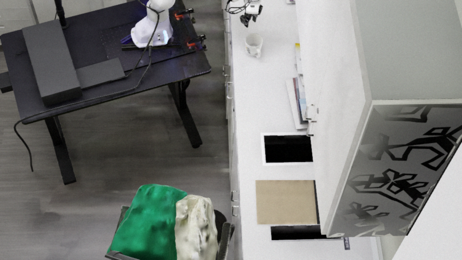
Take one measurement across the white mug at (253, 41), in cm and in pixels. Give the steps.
Physical size ≈ 12.1 cm
Endpoints: (251, 55), (255, 33)
Size in pixels = √((255 - 251)² + (55 - 33)²) = 22 px
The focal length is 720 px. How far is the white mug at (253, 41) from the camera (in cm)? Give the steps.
Depth = focal length × physical size / size in pixels = 720 × 12.1 / 22 = 396.0 cm
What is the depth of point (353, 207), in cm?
257.6
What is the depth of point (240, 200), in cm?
337.2
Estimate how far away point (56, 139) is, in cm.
432.9
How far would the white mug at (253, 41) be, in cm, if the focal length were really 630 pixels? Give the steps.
Depth = focal length × physical size / size in pixels = 630 × 12.1 / 22 = 346.5 cm
